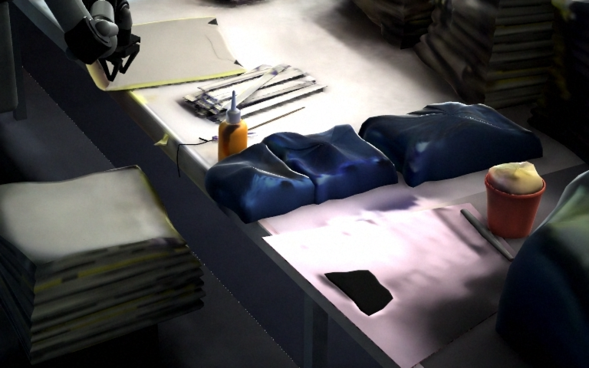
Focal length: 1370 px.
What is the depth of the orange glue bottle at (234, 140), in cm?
306.0
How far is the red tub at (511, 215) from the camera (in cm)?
283.0
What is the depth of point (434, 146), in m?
3.040
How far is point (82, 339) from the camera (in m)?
3.008
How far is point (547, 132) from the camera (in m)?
3.244
